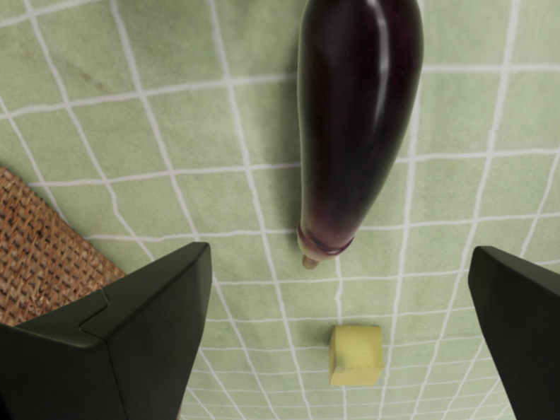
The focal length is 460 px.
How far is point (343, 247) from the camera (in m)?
0.222
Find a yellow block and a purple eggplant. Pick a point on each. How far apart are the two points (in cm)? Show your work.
Yellow block: at (346, 365), depth: about 29.7 cm
Purple eggplant: at (363, 129), depth: about 14.6 cm
Offset in the image plane: about 13.9 cm
Depth offset = 29.7 - 14.6 = 15.1 cm
Straight-line distance = sqrt(offset in the image plane^2 + depth offset^2) = sqrt(13.9^2 + 15.1^2) = 20.5 cm
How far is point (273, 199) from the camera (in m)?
0.234
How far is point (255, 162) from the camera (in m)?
0.217
